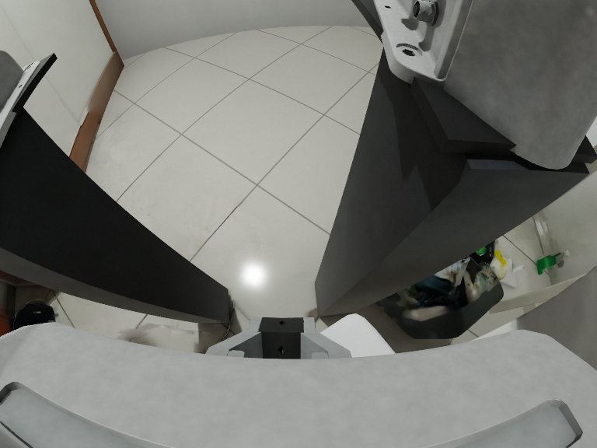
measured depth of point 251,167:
1298 millimetres
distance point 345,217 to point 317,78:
1496 millimetres
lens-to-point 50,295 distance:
990 millimetres
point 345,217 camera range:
412 millimetres
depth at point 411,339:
1007 millimetres
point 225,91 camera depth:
1513 millimetres
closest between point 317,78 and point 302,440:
Point 302,440
